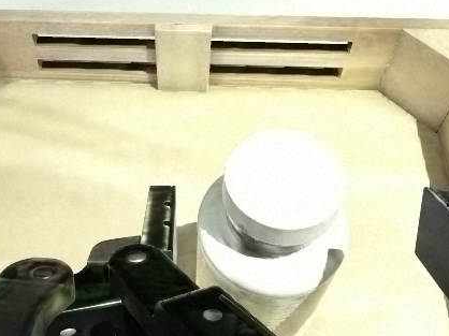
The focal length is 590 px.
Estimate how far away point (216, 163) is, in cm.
31.9
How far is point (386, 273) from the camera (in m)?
0.28
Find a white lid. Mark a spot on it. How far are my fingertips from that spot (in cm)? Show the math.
Where the fingertips would meet: pixel (292, 208), depth ≈ 17.1 cm
White lid: pixel (276, 192), depth ≈ 18.9 cm
Forward = object depth - fingertip depth = 18.9 - 17.1 = 1.8 cm
Right of the fingertips ≈ -0.1 cm
Down from the fingertips ≈ -0.3 cm
Straight-line distance = sqrt(forward^2 + right^2 + down^2) = sqrt(1.8^2 + (-0.1)^2 + (-0.3)^2) = 1.8 cm
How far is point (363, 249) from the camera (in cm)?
28.7
